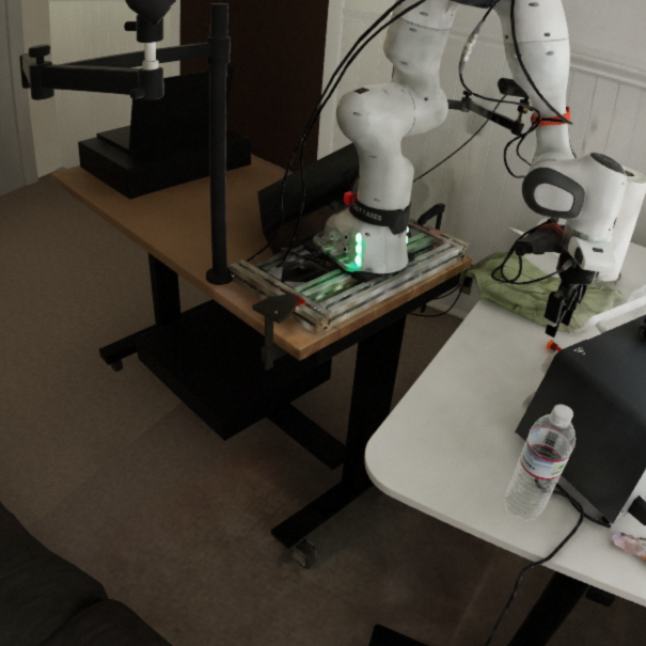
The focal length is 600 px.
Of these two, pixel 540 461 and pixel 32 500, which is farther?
pixel 32 500

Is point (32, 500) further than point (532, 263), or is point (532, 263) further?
point (32, 500)

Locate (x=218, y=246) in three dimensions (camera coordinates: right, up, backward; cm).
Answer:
(-21.8, 15.9, -123.6)

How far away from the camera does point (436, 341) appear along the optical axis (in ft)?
7.93

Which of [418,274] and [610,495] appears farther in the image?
[418,274]

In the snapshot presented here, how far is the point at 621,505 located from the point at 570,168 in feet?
1.81

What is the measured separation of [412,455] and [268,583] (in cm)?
80.9

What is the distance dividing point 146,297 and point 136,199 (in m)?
1.00

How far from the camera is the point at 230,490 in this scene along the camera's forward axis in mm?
1742

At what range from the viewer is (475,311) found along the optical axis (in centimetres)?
125.0

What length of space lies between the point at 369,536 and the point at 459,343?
75.4 centimetres

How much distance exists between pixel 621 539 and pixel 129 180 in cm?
145.5

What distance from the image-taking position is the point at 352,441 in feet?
5.03

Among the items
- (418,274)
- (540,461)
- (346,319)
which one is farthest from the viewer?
(418,274)

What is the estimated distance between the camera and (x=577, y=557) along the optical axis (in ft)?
2.46

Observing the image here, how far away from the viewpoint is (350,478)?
1.61 meters

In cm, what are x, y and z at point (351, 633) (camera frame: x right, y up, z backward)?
(6.4, -78.0, -137.8)

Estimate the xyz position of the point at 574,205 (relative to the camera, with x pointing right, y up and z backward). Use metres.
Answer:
(0.420, 0.197, -0.935)

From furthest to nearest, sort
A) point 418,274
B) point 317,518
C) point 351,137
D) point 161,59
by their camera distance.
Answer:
point 317,518 > point 418,274 > point 351,137 > point 161,59

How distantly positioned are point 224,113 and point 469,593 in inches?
52.07

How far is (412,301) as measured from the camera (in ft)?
4.42

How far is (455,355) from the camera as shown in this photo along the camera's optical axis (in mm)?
1121

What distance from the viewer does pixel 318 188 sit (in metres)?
1.41
